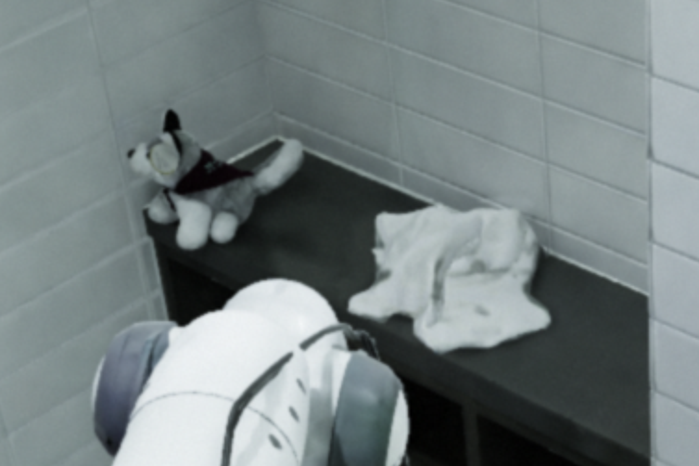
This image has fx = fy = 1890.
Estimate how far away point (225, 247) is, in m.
2.120
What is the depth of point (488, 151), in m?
2.033
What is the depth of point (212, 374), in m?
1.146
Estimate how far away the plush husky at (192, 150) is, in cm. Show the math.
Real size ≈ 13.8 cm
Edge pixels: (161, 120), (251, 206)
Apparent size = √((251 − 161)² + (206 − 120)²) = 124 px
Depth = focal length × real size / apparent size = 1890 × 13.8 / 124 = 210.3 cm
